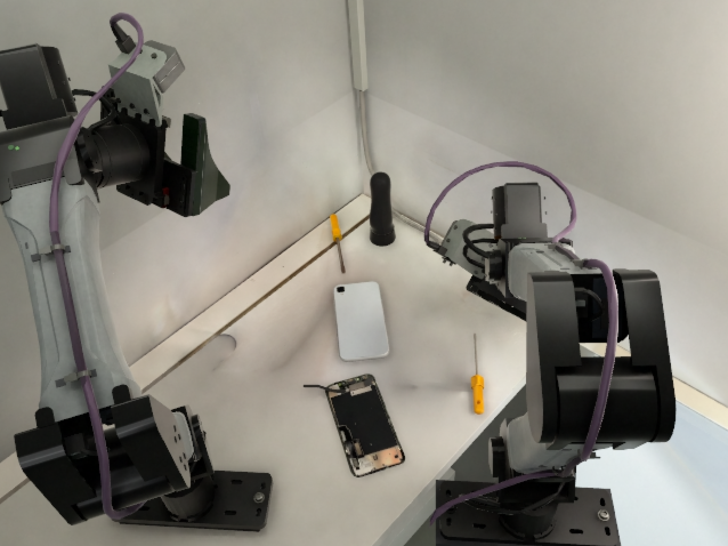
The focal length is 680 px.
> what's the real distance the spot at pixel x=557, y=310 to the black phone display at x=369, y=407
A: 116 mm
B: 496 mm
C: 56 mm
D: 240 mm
B
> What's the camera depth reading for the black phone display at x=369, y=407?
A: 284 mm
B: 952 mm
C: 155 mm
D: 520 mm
B
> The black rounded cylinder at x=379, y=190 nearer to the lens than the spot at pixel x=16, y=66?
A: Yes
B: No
B
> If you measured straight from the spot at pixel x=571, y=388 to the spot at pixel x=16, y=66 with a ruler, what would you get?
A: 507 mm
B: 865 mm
A
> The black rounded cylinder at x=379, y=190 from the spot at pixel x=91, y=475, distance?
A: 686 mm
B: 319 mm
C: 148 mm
A
